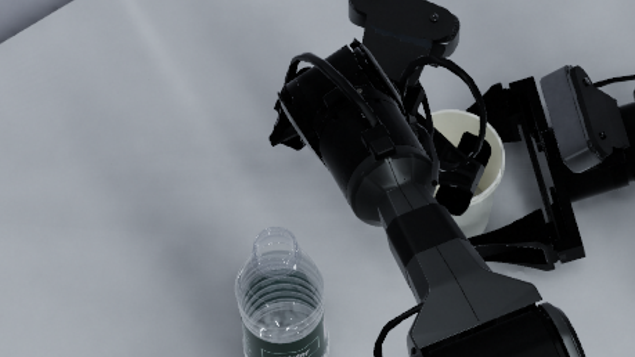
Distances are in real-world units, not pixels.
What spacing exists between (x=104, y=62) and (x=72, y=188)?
0.109m

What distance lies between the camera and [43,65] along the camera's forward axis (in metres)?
2.679

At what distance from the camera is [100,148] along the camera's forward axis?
2.642 metres

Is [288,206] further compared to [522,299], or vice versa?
[288,206]

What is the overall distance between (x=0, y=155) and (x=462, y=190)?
0.419m

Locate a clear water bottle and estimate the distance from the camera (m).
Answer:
[284, 330], 2.453 m

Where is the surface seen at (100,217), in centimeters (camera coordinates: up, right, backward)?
(-2.9, -15.9, -261.3)

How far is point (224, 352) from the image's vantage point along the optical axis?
2.555 meters

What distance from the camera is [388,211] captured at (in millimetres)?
2149

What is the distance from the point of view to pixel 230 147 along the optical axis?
263.7 centimetres

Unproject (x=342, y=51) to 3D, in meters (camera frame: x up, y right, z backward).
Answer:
(0.079, 0.016, -2.233)

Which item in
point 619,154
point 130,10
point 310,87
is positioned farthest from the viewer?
point 130,10

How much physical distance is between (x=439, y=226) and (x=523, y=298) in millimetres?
80

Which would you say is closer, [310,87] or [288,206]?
[310,87]

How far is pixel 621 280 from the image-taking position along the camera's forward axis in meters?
2.567

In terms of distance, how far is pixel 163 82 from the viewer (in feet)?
8.750

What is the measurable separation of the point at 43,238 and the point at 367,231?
23.7 centimetres

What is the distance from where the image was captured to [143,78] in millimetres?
2670
